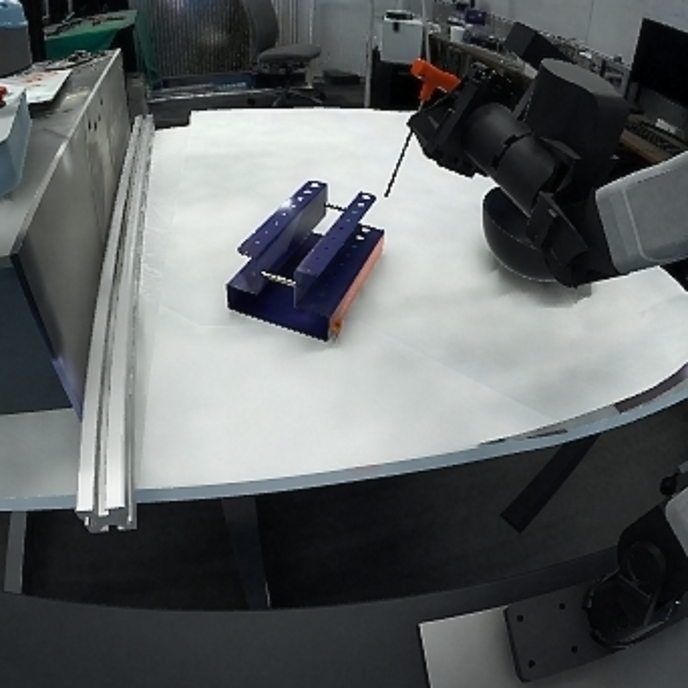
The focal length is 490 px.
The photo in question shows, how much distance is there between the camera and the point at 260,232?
19.97 inches

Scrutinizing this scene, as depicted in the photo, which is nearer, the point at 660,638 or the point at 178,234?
the point at 660,638

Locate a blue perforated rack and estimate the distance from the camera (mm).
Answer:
(288, 274), 589 mm

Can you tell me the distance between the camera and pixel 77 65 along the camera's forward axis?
0.652m

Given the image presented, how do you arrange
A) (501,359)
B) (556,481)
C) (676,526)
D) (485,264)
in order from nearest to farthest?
(676,526), (501,359), (485,264), (556,481)

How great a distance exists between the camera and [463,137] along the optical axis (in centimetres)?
38.9

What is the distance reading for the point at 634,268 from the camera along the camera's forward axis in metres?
0.259

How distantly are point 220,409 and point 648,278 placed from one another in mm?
550

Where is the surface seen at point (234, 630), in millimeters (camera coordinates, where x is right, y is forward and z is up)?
(-83, 348, -237)

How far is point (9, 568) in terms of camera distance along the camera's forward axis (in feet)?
3.185

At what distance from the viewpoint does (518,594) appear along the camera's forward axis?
38.5cm

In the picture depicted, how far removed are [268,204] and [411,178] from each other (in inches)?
10.40

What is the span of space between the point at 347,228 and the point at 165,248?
0.846ft

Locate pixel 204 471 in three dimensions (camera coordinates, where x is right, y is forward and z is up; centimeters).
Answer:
(-11.5, 39.2, -10.9)

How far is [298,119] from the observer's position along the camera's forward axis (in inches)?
38.97

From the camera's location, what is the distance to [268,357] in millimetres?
492

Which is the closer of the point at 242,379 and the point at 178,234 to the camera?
the point at 242,379

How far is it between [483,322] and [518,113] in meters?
0.256
